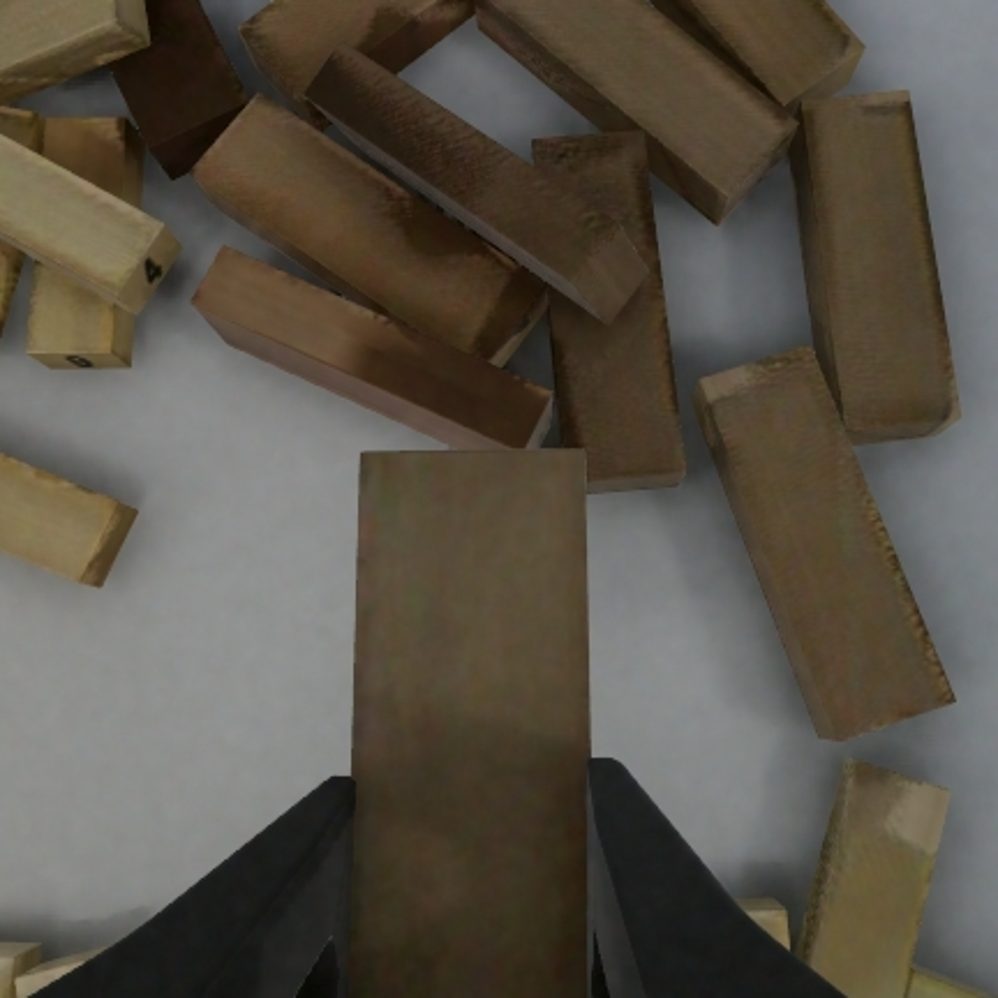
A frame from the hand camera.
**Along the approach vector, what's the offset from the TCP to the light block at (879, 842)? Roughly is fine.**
Ignoring sideways offset, the light block at (879, 842) is ahead of the fingertips along the gripper's pointing direction by 6 centimetres.

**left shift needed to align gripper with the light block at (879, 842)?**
nope

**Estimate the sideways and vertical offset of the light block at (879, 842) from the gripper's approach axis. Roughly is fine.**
The alignment correction needed for the light block at (879, 842) in the tool frame is 6 centimetres right and 5 centimetres down.

